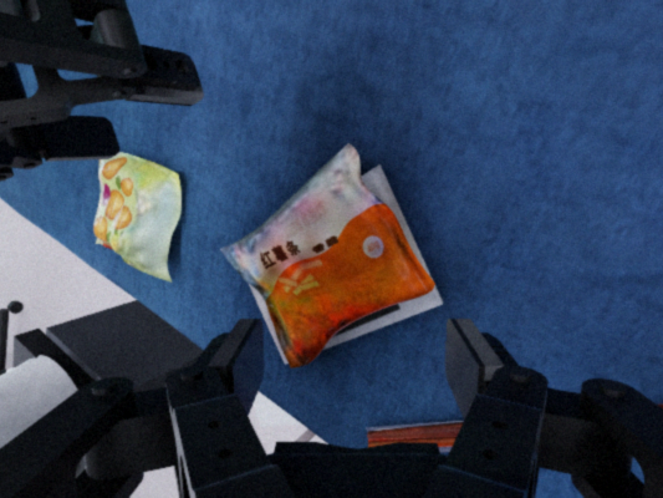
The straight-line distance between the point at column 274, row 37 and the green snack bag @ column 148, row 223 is 17.5 cm.
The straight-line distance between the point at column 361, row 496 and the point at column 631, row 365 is 20.5 cm.
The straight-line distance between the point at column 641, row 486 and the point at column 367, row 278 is 18.4 cm.
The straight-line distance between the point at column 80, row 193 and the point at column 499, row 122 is 39.5 cm.
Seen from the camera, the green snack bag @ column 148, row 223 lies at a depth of 36.7 cm.
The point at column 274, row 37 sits 29.6 cm from the camera.
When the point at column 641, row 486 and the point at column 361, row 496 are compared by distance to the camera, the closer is the point at column 361, row 496.
